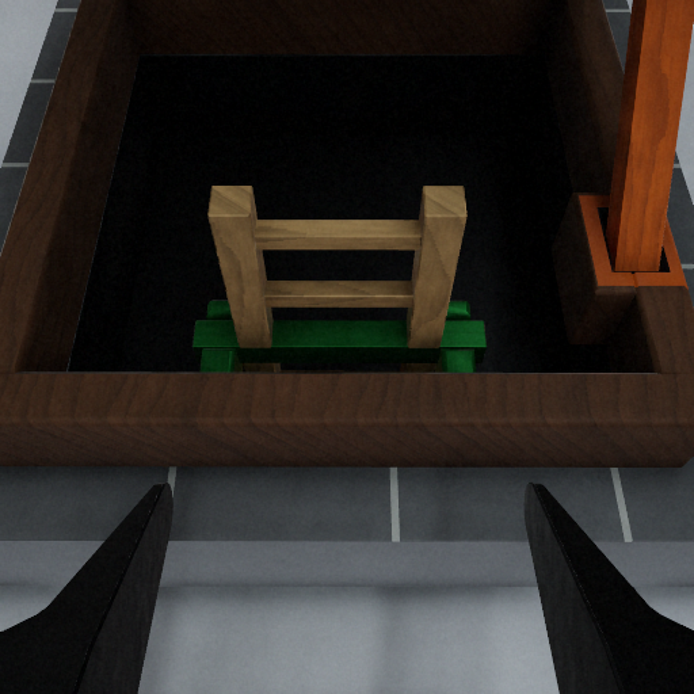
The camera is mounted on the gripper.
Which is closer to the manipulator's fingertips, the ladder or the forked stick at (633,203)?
Closest is the ladder.

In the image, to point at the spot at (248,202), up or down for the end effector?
Up.

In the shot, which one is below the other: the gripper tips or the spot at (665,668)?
In the shot, the spot at (665,668) is below the gripper tips.

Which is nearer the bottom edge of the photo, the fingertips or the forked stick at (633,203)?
The fingertips are closer to the bottom edge than the forked stick at (633,203).

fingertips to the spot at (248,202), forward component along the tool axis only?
About 3.4cm along the axis.

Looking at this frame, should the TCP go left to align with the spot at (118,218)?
Yep.

